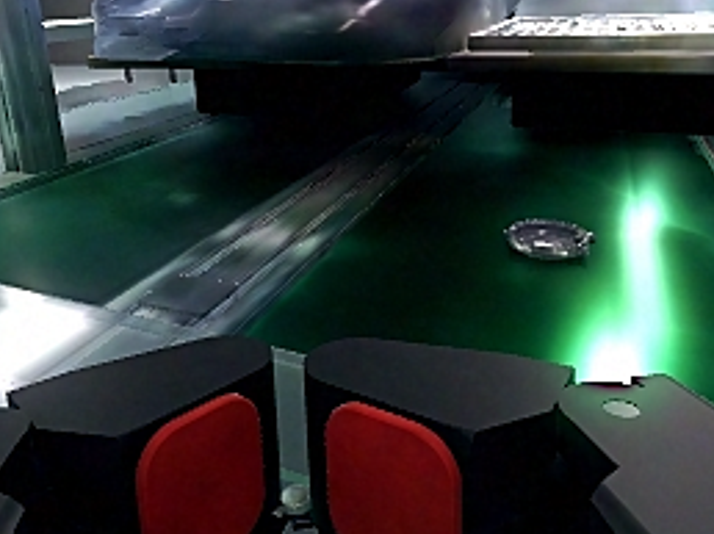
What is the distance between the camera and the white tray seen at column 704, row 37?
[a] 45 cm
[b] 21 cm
a
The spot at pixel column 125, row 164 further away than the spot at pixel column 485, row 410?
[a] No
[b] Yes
b
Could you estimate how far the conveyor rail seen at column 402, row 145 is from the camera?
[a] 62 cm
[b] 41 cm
a
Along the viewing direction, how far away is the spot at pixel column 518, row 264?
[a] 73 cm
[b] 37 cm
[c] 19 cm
b
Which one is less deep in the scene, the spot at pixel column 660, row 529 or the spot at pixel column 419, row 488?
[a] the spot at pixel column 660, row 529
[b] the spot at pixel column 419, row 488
a
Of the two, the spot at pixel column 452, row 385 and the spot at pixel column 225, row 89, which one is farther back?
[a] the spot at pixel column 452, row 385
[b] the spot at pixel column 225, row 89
b
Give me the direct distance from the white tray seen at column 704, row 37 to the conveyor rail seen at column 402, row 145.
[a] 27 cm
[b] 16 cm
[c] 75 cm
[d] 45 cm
a
